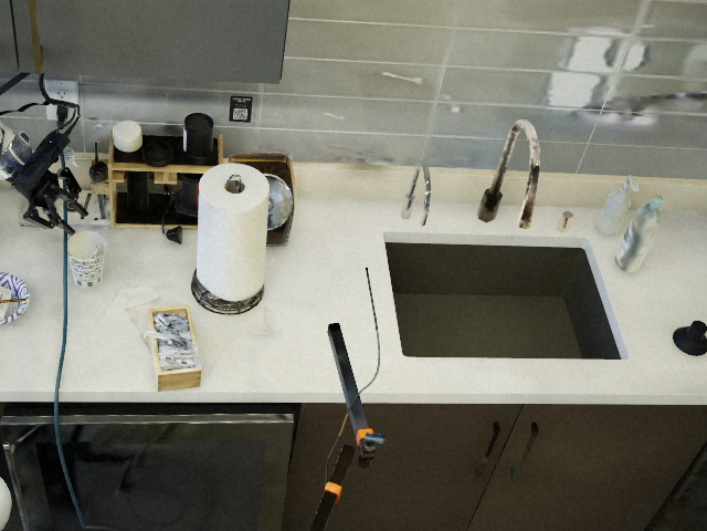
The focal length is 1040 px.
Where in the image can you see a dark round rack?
[197,283]

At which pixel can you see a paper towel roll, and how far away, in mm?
(229,256), 2176 mm

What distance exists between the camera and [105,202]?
8.112ft

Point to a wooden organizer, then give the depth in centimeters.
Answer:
(159, 202), 249.6 centimeters

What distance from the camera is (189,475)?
2.31m

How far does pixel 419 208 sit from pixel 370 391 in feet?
1.94

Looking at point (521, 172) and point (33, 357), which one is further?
point (521, 172)

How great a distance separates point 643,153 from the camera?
2623 millimetres

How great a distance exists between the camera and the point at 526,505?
8.714 feet

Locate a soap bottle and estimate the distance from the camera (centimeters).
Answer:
(631, 245), 251.1 centimeters

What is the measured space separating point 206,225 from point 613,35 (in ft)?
3.30

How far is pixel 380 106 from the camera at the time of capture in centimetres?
242.9

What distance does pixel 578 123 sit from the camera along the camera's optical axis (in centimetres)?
252.8

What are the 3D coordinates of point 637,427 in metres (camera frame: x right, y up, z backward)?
(0.658, -0.375, -2.430)

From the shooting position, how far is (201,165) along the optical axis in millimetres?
2341

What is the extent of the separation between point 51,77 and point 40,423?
29.62 inches

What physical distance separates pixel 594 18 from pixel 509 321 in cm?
81.5

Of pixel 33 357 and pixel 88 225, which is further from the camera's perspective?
pixel 88 225

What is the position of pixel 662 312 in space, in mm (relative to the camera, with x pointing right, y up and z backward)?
(735, -112, -2500)

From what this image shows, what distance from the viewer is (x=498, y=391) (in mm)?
2271

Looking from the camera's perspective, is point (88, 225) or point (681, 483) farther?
point (681, 483)

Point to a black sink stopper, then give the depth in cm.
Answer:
[684, 337], 242.4 cm
